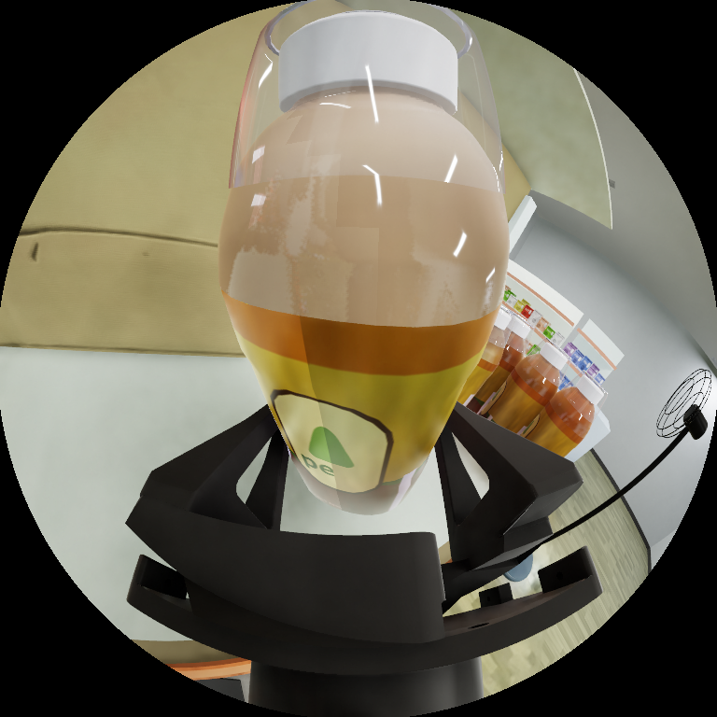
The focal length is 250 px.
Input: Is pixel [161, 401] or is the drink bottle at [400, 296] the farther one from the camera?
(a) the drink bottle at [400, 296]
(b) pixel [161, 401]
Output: (b)
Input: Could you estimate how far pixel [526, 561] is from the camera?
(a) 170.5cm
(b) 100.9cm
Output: (b)
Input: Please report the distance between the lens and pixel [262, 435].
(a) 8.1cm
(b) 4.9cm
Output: (a)
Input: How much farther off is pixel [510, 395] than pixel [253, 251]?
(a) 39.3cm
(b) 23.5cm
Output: (b)
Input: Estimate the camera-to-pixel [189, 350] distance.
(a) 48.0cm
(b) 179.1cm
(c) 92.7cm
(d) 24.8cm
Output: (d)
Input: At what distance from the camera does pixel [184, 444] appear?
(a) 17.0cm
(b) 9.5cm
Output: (a)
